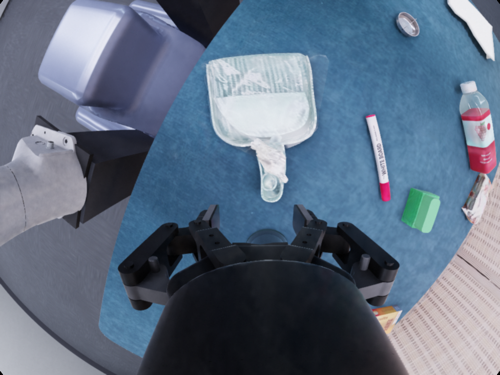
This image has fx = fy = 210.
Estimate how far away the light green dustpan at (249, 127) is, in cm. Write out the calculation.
Real size ~ 13.9 cm
Opposite edges: (212, 127), (317, 127)
Apparent size = 317 - 212 = 105 px
Depth = focal length * real size / apparent size = 210 * 13.9 / 105 = 27.8 cm
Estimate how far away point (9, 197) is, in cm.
15.3
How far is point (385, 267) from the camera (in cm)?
8.2
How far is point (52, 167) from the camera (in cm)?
24.2
